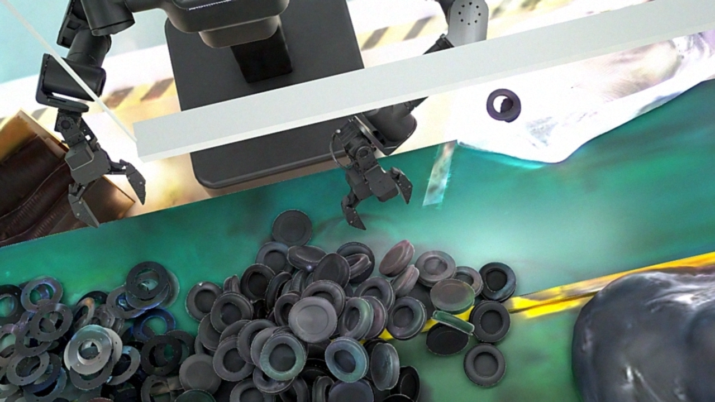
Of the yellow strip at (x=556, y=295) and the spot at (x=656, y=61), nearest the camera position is the yellow strip at (x=556, y=295).
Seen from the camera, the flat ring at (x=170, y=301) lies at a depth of 1.9 m.
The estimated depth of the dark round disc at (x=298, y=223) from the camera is 1.9 m.
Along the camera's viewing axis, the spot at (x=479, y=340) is 1.9 m out.
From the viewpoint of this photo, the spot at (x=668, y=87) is 2.0 m away.
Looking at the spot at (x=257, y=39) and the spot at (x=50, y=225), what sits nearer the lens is the spot at (x=257, y=39).
